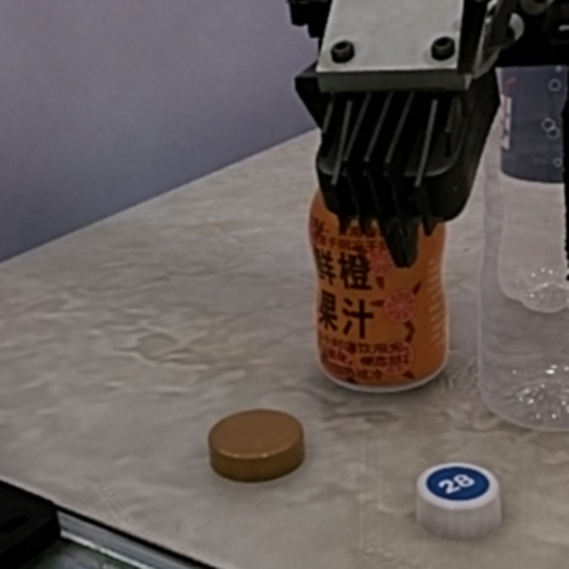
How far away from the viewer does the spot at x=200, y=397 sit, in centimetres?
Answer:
roughly 48.0 cm
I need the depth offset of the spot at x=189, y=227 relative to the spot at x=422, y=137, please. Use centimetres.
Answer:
roughly 48.4 cm
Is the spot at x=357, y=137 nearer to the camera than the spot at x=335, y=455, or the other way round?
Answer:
the spot at x=357, y=137
